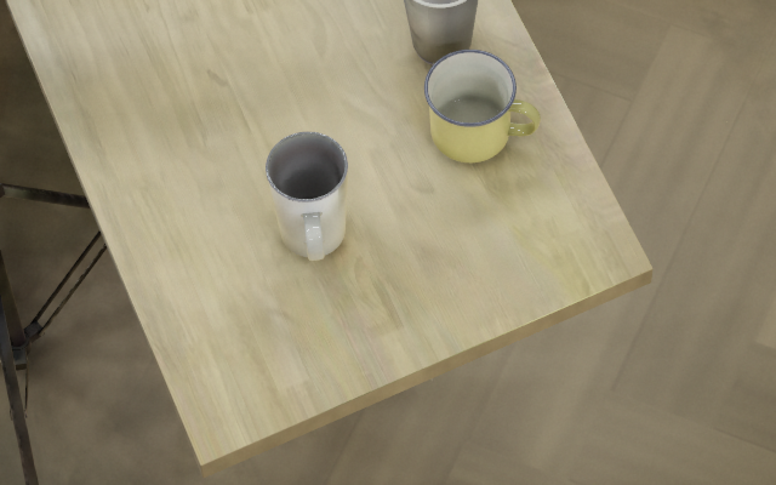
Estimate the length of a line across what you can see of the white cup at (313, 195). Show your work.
Physical size ≈ 7.7 cm
Opposite edges: (271, 195), (346, 195)
Size in pixels = 346 − 271 = 75 px
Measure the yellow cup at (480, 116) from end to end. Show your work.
Physical size ≈ 11.9 cm
Opposite edges: (444, 55), (500, 151)
Size in pixels = √((500 − 444)² + (151 − 55)²) = 111 px
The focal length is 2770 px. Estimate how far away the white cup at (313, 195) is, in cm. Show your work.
Distance from the camera = focal length × physical size / size in pixels = 2770 × 7.7 / 75 = 284.4 cm
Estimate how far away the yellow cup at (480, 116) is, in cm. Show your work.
Distance from the camera = focal length × physical size / size in pixels = 2770 × 11.9 / 111 = 297.0 cm
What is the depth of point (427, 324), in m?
2.856
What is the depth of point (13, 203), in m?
3.740
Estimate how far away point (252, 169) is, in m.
2.959
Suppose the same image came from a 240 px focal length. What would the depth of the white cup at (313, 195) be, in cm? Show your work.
Distance from the camera = focal length × physical size / size in pixels = 240 × 7.7 / 75 = 24.6 cm
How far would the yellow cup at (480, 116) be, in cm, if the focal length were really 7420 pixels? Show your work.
Distance from the camera = focal length × physical size / size in pixels = 7420 × 11.9 / 111 = 795.5 cm
